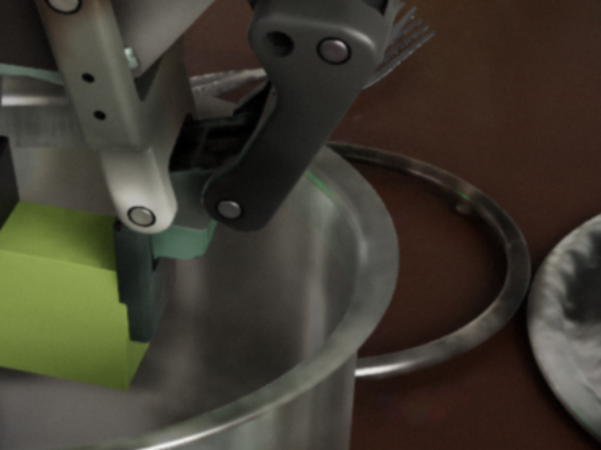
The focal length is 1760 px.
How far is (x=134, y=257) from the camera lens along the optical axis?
359mm

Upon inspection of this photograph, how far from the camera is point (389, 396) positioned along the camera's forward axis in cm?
45.2

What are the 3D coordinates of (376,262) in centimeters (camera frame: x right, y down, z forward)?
(1.5, 0.8, 35.0)

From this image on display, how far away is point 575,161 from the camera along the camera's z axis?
0.572 metres

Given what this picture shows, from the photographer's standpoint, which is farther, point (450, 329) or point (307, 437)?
point (450, 329)

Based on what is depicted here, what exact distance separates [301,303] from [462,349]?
0.072 m

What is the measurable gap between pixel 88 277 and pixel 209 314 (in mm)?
68

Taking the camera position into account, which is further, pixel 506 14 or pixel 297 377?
pixel 506 14

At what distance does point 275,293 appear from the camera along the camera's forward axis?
412 millimetres

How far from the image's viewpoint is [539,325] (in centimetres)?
47.4

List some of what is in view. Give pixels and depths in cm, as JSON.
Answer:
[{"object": "small green toy block", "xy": [77, 320], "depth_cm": 37.6}, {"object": "metal paper towel holder", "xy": [505, 307], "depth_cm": 47.5}]

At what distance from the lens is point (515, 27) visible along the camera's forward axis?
668 millimetres

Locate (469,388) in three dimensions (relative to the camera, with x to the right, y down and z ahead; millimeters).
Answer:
(44, 42, 456)

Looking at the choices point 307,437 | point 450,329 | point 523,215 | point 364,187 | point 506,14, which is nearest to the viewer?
point 307,437

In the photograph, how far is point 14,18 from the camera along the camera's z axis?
320 mm

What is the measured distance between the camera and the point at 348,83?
0.310 meters

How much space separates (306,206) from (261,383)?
0.185ft
